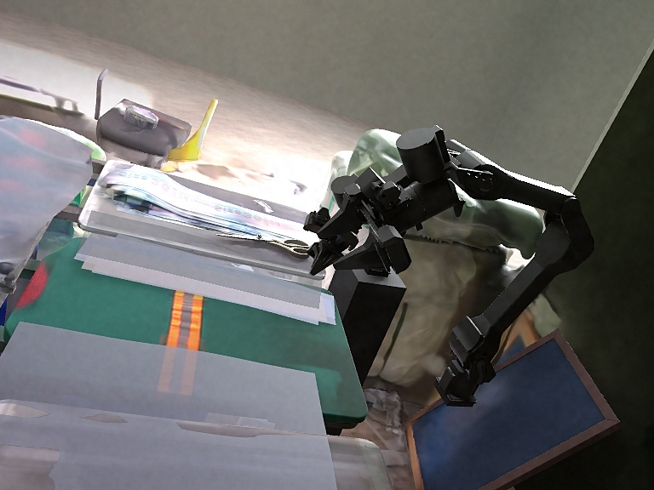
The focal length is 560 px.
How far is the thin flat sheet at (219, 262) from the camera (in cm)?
110.8
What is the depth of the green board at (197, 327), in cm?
97.6
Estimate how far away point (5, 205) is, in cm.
112.5
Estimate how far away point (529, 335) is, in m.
2.234
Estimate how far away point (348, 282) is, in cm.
143.8
